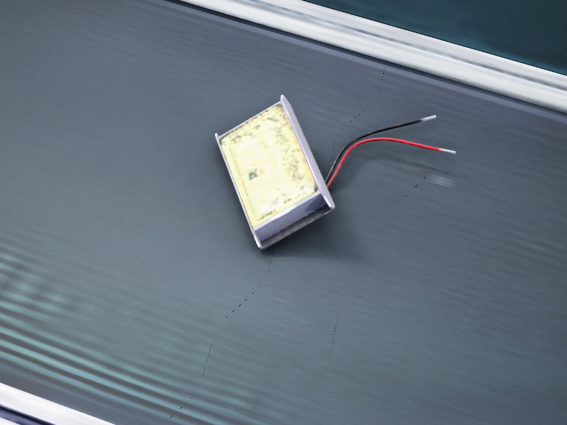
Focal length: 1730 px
deeper object, point column 112, row 416 vs point column 562, row 78: point column 562, row 78
deeper object, point column 233, row 261 vs point column 50, row 29: point column 50, row 29
measured depth of the yellow battery pack at column 284, row 197: 1.156 m
point column 290, row 381 camera range: 1.079 m
